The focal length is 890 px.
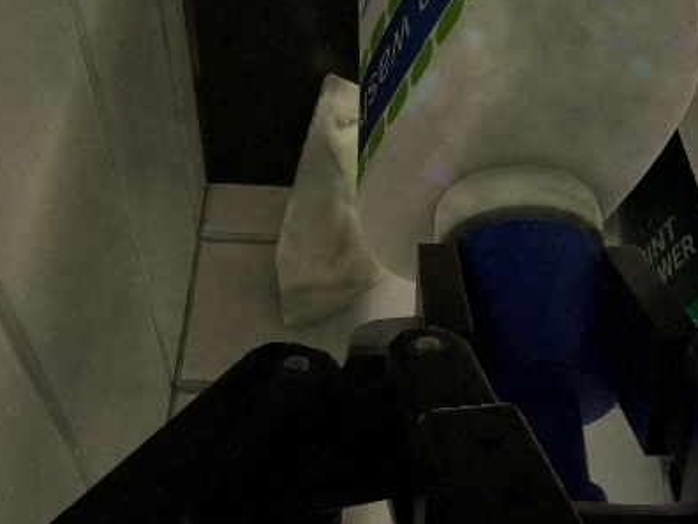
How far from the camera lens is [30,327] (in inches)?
7.25

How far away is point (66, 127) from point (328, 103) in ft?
0.563

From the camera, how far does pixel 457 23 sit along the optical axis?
168 millimetres

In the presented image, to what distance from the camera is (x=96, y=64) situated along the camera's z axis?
221mm

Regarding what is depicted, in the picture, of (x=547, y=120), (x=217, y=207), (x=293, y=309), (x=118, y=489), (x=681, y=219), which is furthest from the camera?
(x=217, y=207)

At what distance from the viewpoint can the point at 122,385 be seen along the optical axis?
267 mm

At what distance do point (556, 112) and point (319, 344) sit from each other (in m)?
0.224

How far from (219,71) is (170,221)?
7.0 cm

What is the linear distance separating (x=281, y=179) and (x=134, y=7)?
161mm

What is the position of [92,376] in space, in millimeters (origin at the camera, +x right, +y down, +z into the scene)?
(-67, 30, 233)

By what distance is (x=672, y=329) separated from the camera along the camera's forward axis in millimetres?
135

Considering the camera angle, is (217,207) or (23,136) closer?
(23,136)

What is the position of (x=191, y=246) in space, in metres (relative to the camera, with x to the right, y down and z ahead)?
(-0.067, -0.007, 0.379)

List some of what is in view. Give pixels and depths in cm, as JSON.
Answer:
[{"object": "white lotion bottle", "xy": [582, 43], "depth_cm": 14.9}]

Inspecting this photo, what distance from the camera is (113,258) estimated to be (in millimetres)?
249

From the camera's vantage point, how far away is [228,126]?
0.383 metres

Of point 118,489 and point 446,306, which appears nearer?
point 118,489

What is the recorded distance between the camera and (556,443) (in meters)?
0.144
